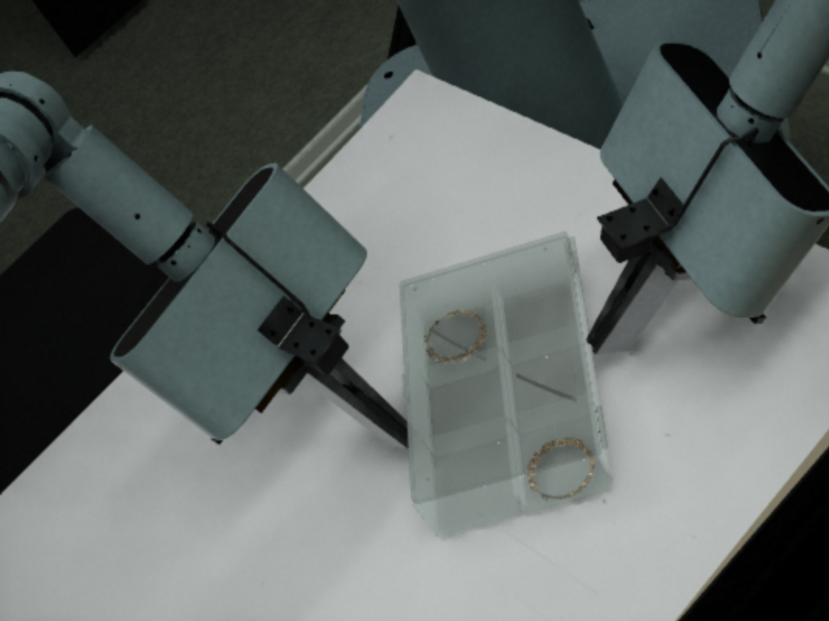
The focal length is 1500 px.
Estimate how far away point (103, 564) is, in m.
1.043
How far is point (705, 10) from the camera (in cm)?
175.4
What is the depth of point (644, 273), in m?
0.926
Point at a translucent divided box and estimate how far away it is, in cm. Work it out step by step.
Location: (515, 402)
Edge pixels: (406, 400), (595, 370)
Size in the image = sqrt((595 - 406)^2 + (400 - 370)^2) = 191 px
Real size: about 12.6 cm
Distance = focal length * real size / size in the image = 1500 * 12.6 / 191 = 99.0 cm
